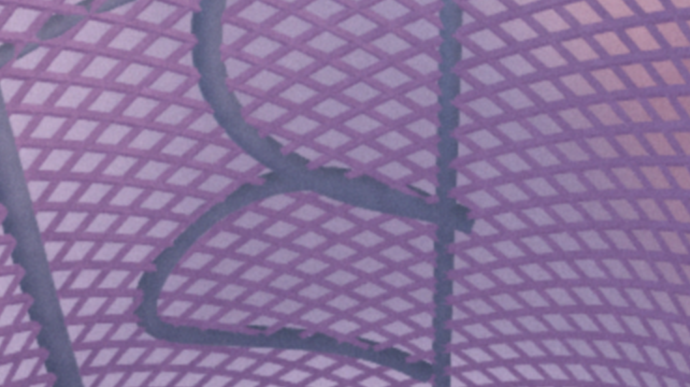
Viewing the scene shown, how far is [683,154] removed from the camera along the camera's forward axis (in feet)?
0.435

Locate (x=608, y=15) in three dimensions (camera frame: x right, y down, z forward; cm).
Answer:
(2.4, -1.6, 13.1)

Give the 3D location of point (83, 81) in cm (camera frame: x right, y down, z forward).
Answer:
(-2.5, -1.1, 14.0)

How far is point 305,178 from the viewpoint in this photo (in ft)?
0.512

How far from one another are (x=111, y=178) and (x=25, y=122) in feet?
0.040

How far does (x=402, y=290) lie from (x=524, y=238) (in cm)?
1.8

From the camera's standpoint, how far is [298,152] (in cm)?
15.6

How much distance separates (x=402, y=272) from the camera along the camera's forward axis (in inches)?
6.49

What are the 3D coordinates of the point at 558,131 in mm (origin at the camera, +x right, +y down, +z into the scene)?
(21, -6, 145)

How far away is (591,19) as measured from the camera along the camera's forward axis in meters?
0.134

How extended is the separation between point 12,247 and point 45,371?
0.77 inches

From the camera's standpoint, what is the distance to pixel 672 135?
0.435ft

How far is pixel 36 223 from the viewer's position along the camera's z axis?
145 millimetres

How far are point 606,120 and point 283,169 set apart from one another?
3.5cm

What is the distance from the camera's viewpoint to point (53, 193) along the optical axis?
14.7cm

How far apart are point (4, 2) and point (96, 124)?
1.9 cm

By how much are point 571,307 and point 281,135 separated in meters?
0.037

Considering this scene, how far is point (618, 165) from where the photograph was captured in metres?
0.140
